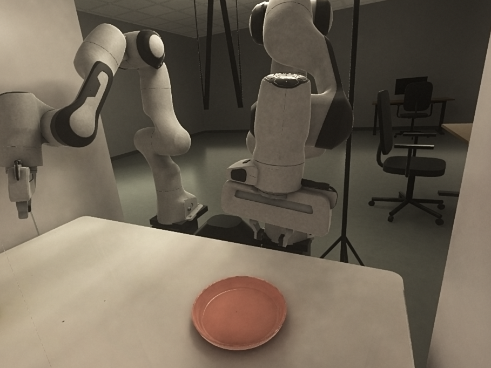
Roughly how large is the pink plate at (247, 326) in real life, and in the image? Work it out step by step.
Physical size ≈ 19.2 cm
Opposite edges: (191, 312), (286, 312)
Size in pixels = 286 − 191 = 95 px
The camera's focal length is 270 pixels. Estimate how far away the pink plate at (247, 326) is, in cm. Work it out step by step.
Depth = focal length × physical size / size in pixels = 270 × 19.2 / 95 = 54.6 cm
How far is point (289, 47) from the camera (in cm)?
57.4
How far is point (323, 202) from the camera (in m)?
0.44
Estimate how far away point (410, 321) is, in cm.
142.5
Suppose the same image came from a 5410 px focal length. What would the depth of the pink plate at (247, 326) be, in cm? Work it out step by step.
Depth = focal length × physical size / size in pixels = 5410 × 19.2 / 95 = 1093.4 cm
